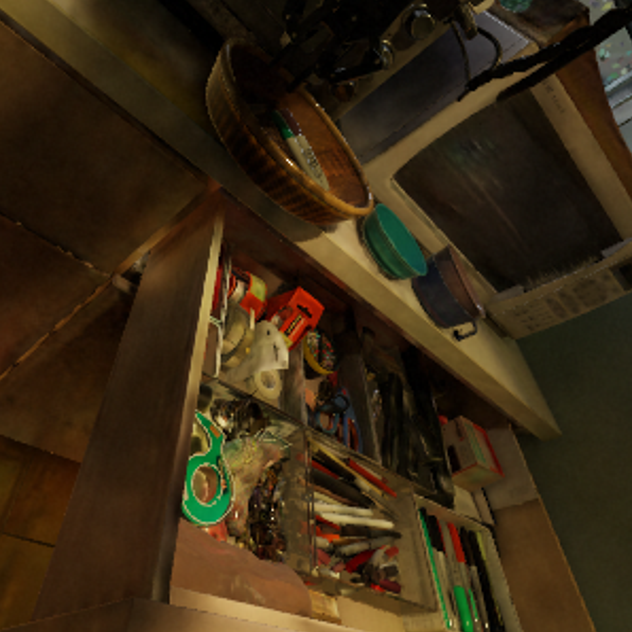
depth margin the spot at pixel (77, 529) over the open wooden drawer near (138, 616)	12.0 centimeters
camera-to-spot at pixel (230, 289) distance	58.7 centimeters
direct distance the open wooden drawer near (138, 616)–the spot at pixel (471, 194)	64.4 centimeters
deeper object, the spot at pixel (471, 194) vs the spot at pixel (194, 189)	The spot at pixel (471, 194)
